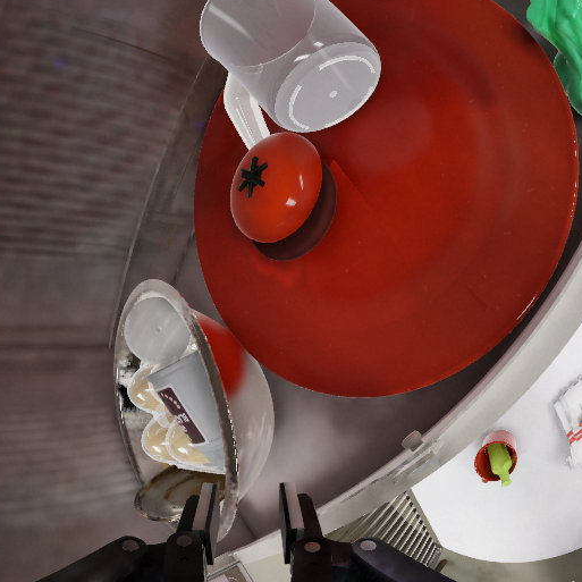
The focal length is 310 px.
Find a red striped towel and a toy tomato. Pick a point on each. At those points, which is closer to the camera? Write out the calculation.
Red striped towel: pixel (579, 410), depth ≈ 30.9 cm
Toy tomato: pixel (289, 210), depth ≈ 15.0 cm
Compare the depths: 15.0 < 30.9
Closer: toy tomato
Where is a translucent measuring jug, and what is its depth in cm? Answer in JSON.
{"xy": [291, 40], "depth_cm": 10.2}
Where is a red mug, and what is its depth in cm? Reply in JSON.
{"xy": [487, 471], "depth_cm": 41.2}
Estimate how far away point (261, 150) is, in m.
0.163
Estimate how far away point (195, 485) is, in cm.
20.3
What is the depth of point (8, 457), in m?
0.175
